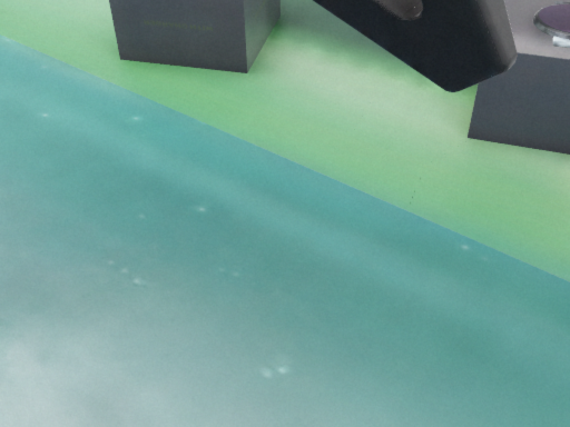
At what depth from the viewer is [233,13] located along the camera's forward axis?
1.409 feet

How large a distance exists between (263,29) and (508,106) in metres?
0.191

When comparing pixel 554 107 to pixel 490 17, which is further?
pixel 554 107

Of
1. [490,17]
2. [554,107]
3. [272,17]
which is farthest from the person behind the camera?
[272,17]

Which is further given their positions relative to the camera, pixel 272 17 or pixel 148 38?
pixel 272 17

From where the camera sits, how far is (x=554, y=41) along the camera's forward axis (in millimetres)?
360

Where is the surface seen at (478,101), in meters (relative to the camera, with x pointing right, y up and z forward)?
(0.110, 0.064, 0.377)

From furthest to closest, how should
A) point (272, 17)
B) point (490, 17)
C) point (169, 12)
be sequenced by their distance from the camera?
point (272, 17) → point (169, 12) → point (490, 17)

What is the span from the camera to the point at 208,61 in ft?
1.499

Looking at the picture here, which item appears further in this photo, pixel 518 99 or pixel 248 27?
pixel 248 27

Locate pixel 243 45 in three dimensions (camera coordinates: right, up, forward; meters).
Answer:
(-0.028, 0.113, 0.442)

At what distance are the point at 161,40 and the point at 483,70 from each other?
0.382 metres

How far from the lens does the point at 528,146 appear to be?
38.5 centimetres

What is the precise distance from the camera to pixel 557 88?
0.358 m

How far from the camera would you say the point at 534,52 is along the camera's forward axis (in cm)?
35.2

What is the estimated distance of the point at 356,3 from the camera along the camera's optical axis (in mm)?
109

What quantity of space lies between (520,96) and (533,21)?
0.047 meters

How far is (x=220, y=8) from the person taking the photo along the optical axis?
42.9cm

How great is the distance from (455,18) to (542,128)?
11.91 inches

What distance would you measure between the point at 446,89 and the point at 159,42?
376mm

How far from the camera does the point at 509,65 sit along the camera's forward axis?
0.332 ft

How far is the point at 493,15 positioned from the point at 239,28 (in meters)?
0.357

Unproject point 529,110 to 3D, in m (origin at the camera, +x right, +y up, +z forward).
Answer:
(0.137, 0.058, 0.371)
